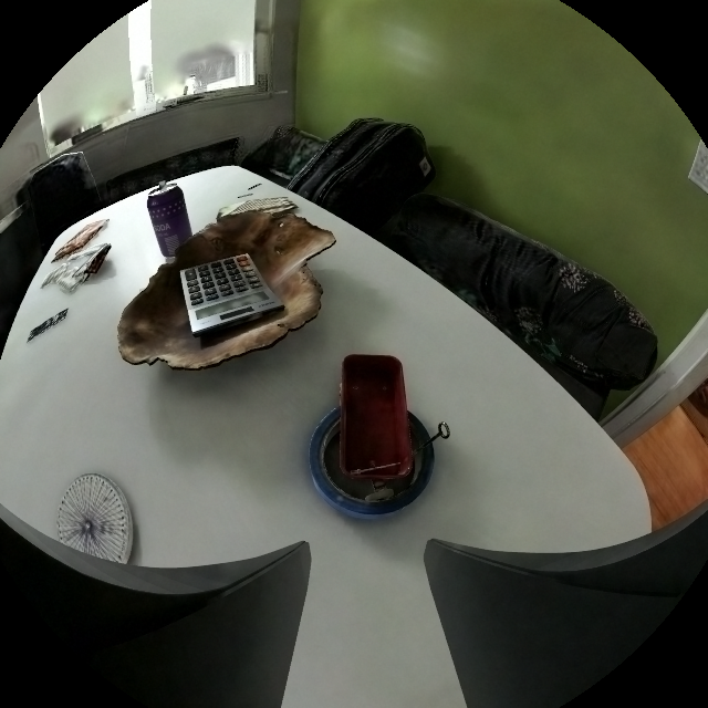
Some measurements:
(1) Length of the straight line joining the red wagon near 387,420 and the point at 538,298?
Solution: 0.61m
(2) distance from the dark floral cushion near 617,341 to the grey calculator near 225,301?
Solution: I'd say 0.75m.
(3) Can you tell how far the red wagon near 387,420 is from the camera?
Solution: Depth: 0.22m.
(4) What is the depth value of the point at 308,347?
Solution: Its depth is about 0.29m.
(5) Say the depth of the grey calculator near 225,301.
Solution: It's roughly 0.28m from the lens.
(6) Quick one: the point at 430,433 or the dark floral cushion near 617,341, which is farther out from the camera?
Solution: The dark floral cushion near 617,341 is further away.
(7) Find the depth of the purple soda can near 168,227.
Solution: Maybe 0.35m.
